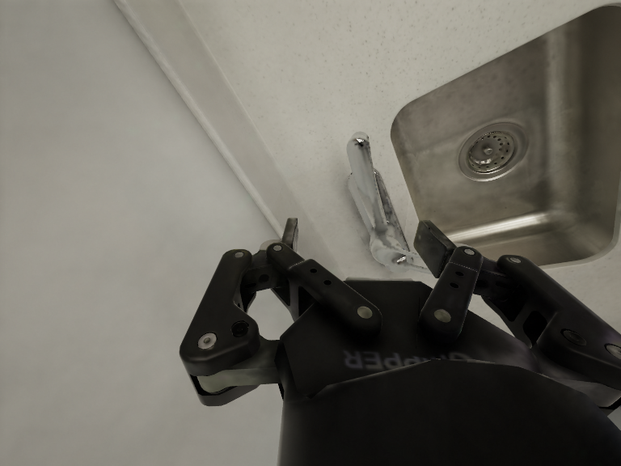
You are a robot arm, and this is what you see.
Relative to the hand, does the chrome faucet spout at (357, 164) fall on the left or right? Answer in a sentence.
To grasp the chrome faucet spout, the jaws have to slide right.

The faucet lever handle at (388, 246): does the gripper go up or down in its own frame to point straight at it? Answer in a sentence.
For pointing at the faucet lever handle at (388, 246), the required vertical shift in the gripper frame is down.

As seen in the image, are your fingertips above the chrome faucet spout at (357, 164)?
No.

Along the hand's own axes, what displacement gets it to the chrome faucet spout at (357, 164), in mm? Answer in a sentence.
The hand-frame displacement from the fingertips to the chrome faucet spout at (357, 164) is 18 mm to the right, 18 mm up and 109 mm forward.

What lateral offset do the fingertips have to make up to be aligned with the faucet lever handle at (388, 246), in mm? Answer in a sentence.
The lateral shift required before the jaws line up with the faucet lever handle is 88 mm to the right.

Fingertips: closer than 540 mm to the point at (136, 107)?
Yes

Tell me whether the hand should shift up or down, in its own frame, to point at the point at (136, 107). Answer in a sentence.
In the gripper frame, the vertical direction toward the point at (136, 107) is up.

